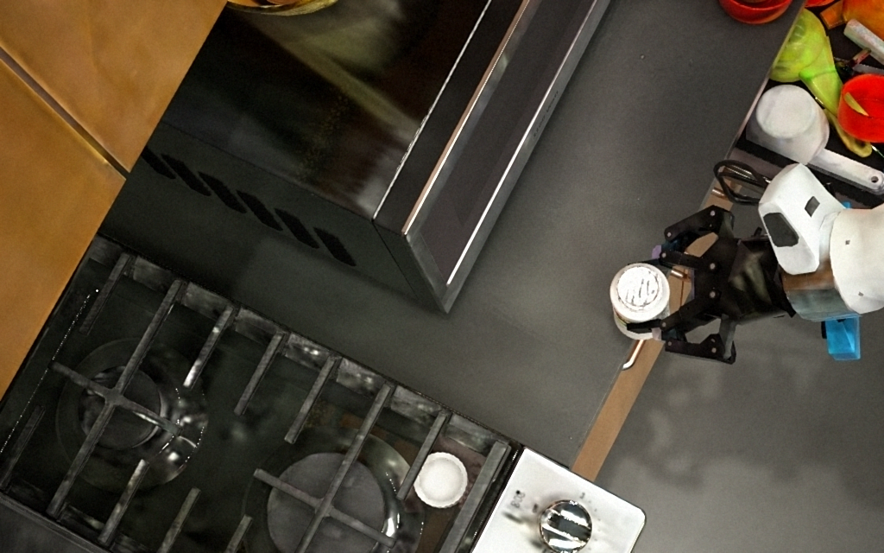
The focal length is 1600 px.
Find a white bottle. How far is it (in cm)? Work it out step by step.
Position in the image: (635, 287)
Opposite edges: (611, 301), (669, 301)
Apparent size = 669 − 611 = 58 px
True size ≈ 5.1 cm
Distance = focal length × true size / apparent size = 1600 × 5.1 / 58 = 140.7 cm
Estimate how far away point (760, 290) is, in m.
1.345
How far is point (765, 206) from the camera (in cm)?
129.4
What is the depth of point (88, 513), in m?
1.557
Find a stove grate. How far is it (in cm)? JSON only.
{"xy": [134, 266], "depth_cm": 155.4}
